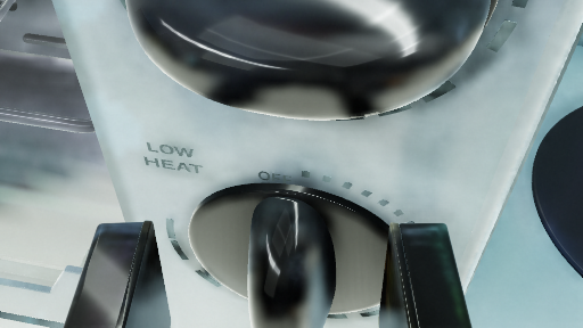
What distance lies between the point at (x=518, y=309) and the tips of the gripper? 9 cm
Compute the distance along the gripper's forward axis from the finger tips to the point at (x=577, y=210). 6 cm
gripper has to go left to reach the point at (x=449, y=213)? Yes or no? No
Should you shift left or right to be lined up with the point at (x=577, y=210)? Right
